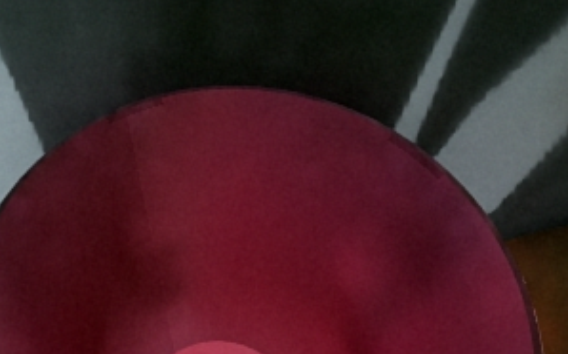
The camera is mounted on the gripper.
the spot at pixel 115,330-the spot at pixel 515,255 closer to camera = spot at pixel 115,330
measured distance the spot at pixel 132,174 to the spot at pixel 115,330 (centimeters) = 5
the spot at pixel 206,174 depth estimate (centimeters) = 10
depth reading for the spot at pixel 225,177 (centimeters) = 10
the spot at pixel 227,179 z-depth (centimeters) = 10
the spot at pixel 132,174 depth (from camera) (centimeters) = 9
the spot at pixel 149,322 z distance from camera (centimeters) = 13
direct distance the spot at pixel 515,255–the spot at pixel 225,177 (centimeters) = 8
